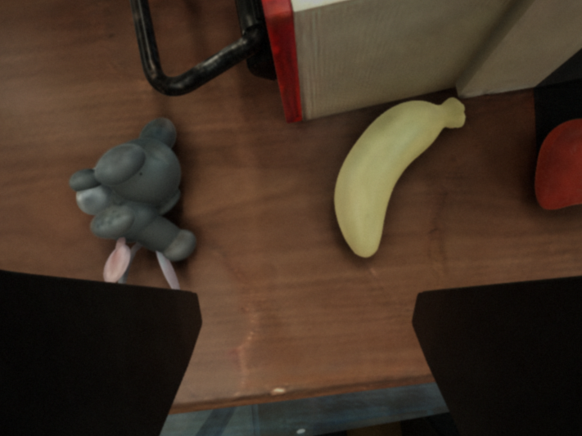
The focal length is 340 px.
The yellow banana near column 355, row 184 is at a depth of 163mm.
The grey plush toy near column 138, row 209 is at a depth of 167mm.
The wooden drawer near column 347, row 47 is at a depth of 135mm.
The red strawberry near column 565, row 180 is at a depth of 157mm.
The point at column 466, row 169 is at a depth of 185mm.
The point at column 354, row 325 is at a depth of 179mm.
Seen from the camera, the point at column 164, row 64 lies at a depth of 207mm.
